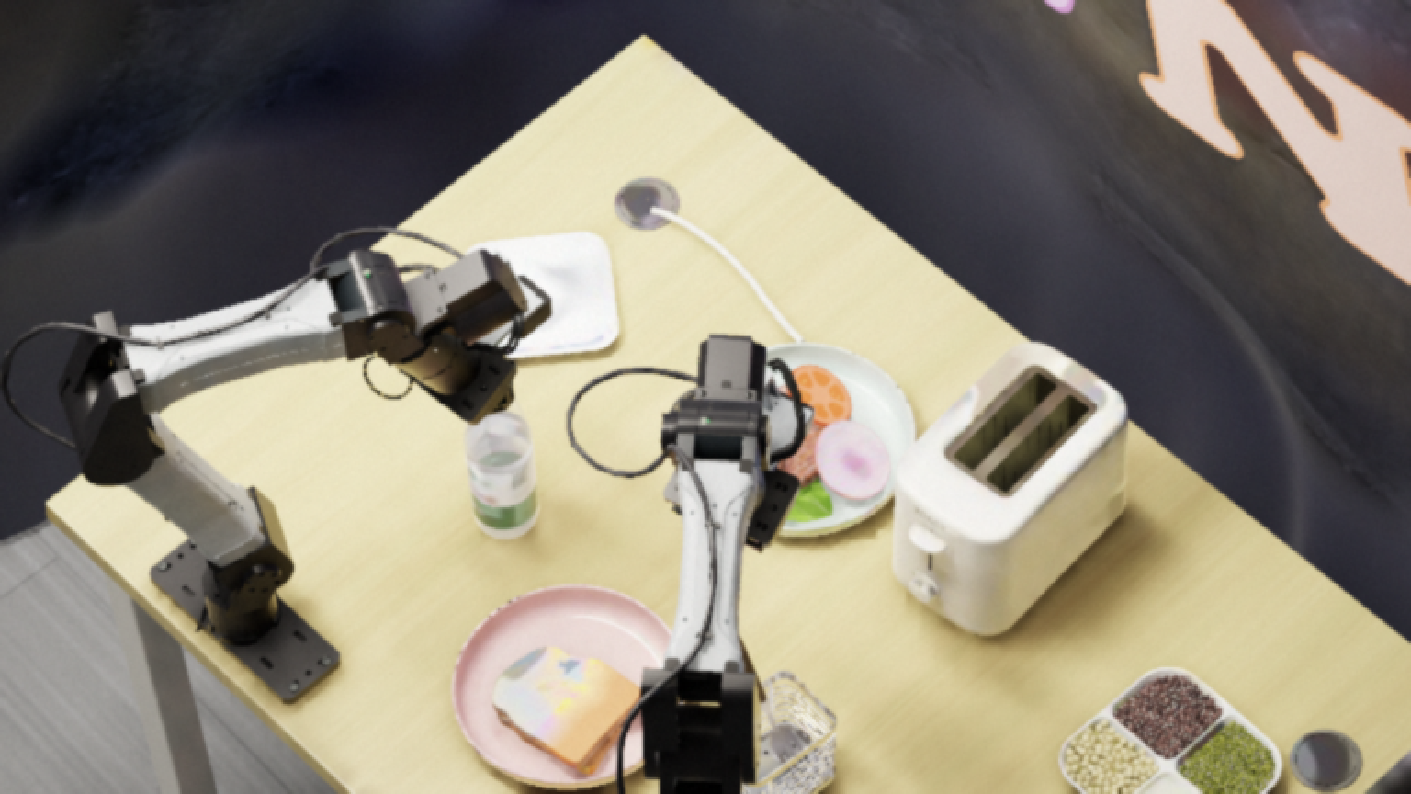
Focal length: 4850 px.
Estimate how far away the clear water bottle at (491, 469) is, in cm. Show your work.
Physical span ≈ 6.2 cm
Endpoints: (466, 473), (534, 465)
Span in pixels = √((534 - 466)² + (473 - 465)²) = 68 px
Distance = focal length · physical span / span in pixels = 4850 · 6.2 / 68 = 442.2 cm
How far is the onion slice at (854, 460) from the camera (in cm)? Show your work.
Physical span ≈ 7.0 cm
Endpoints: (815, 460), (888, 460)
Span in pixels = 888 - 815 = 73 px
Distance = focal length · physical span / span in pixels = 4850 · 7.0 / 73 = 465.1 cm
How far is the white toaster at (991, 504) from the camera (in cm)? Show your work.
Physical span ≈ 26.1 cm
Endpoints: (907, 591), (1108, 384)
Span in pixels = √((1108 - 907)² + (591 - 384)²) = 289 px
Distance = focal length · physical span / span in pixels = 4850 · 26.1 / 289 = 438.0 cm
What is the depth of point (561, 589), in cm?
442.2
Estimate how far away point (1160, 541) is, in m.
4.460
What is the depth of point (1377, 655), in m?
4.380
